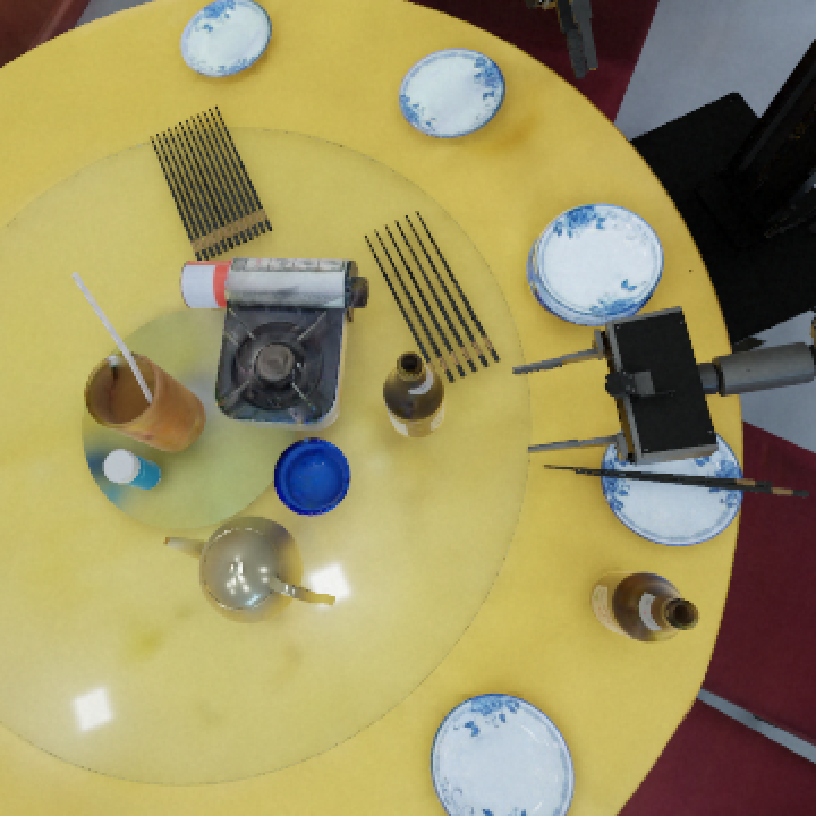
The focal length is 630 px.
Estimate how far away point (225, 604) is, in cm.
75.7
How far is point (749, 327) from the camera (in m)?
1.249
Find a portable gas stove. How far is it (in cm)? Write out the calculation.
Pixel: (264, 302)
Edges: (271, 428), (274, 258)
Size in pixels = sqrt((274 - 271)**2 + (428 - 258)**2) = 170 px
Real size ~ 23.6 cm
Distance from the camera = focal length * real size / size in pixels = 630 * 23.6 / 170 = 87.5 cm
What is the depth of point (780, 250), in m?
1.277
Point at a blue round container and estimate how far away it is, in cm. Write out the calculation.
Pixel: (309, 461)
Edges: (312, 438), (312, 516)
Size in pixels = 516 - 438 = 78 px
Real size ~ 10.2 cm
Distance from the camera = focal length * real size / size in pixels = 630 * 10.2 / 78 = 82.4 cm
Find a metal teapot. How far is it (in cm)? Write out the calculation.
Pixel: (257, 558)
Edges: (234, 519), (263, 620)
Size in pixels = sqrt((263 - 234)**2 + (620 - 519)**2) = 105 px
Real size ~ 12.7 cm
Distance from the camera = focal length * real size / size in pixels = 630 * 12.7 / 105 = 76.2 cm
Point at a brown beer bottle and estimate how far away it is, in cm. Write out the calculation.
Pixel: (409, 400)
Edges: (383, 395), (444, 395)
Size in pixels = 444 - 383 = 61 px
Real size ~ 7.1 cm
Distance from the camera = focal length * real size / size in pixels = 630 * 7.1 / 61 = 73.3 cm
